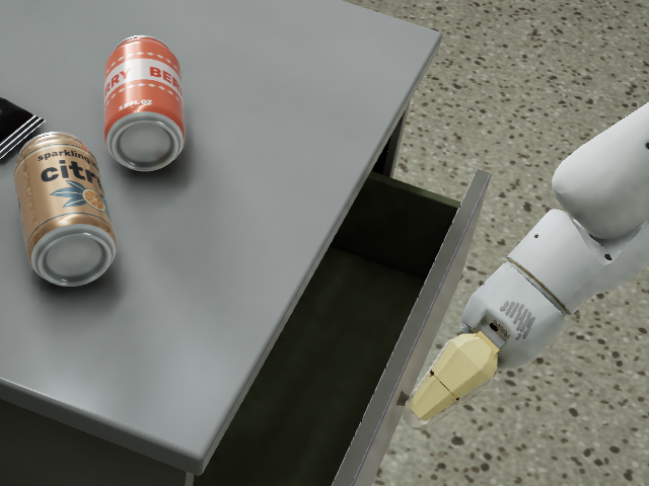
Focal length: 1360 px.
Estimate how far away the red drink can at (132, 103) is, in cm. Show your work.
Real size ≈ 6.4 cm
Edges: (104, 103), (183, 103)
Size in the image = 183 - 104 = 79 px
Depth = focal length × real size / size in the image = 1360 × 6.4 / 79 = 110.2 cm
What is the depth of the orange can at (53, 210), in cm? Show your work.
Real size ≈ 6.4 cm
Edges: (20, 217), (106, 200)
Size in the image = √((106 - 20)² + (217 - 200)²) = 88 px
Depth = focal length × real size / size in the image = 1360 × 6.4 / 88 = 98.9 cm
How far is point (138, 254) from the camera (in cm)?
104.5
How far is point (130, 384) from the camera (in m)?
0.95
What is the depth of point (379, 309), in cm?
142.1
